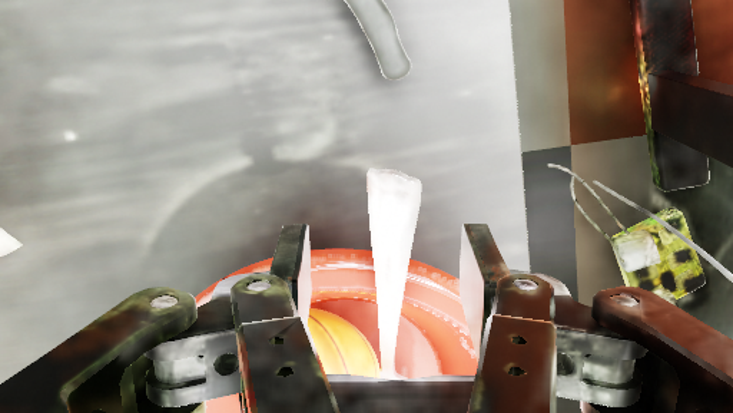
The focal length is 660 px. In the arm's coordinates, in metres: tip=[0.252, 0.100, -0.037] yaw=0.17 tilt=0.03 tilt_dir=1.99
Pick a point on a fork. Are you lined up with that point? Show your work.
Fork: at (392, 218)
Where the gripper would land: (383, 213)
Error right in the image ≈ 0.003 m
Error up in the image ≈ -0.001 m
Image right, in the arm's axes = (cos(yaw), sin(yaw)) = (cos(0.17), sin(0.17)) = (0.986, 0.169)
Image up, in the arm's axes = (-sin(yaw), cos(yaw)) = (-0.169, 0.986)
Move = error right × image right + error up × image up = 0.003 × (0.986, 0.169) + (-0.001) × (-0.169, 0.986) = (0.003, 0.000) m
Target = tip + move = (0.252, 0.100) + (0.003, 0.000) = (0.255, 0.100) m
Distance to move = √(0.003² + 0.000²) = 0.003 m
Lined up (within 0.02 m)? 0.003 < 0.02, so yes
